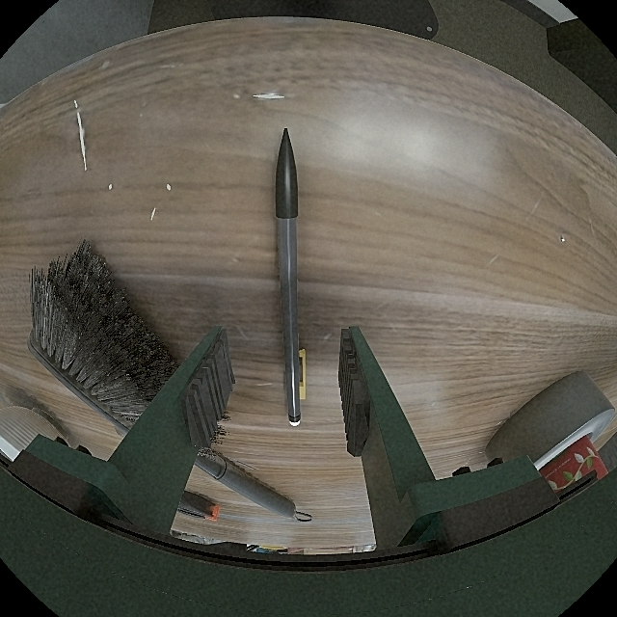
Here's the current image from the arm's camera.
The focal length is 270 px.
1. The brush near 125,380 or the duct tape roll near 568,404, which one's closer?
The brush
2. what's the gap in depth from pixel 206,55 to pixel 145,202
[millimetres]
About 29 millimetres
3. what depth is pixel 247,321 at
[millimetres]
About 124 millimetres
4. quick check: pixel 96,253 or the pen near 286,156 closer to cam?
The pen near 286,156
